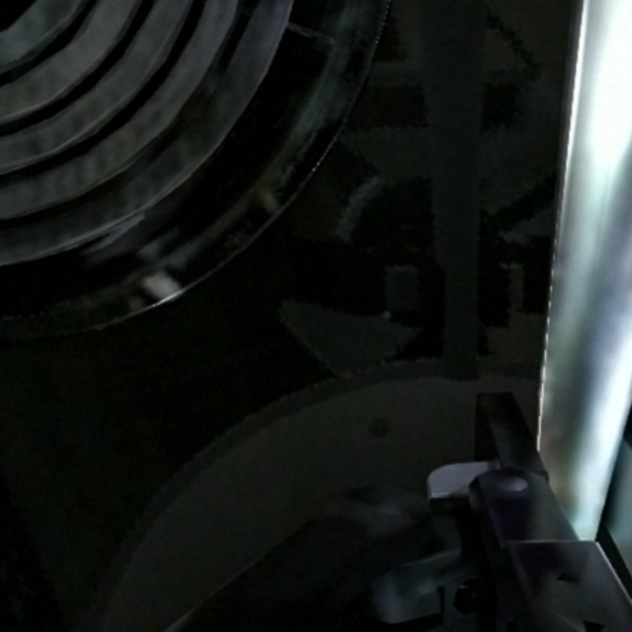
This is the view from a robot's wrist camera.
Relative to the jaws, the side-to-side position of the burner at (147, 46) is 3.5 in left.
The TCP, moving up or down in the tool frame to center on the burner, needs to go 3.0 in up.
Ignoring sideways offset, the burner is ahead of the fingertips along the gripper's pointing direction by 2.0 in.
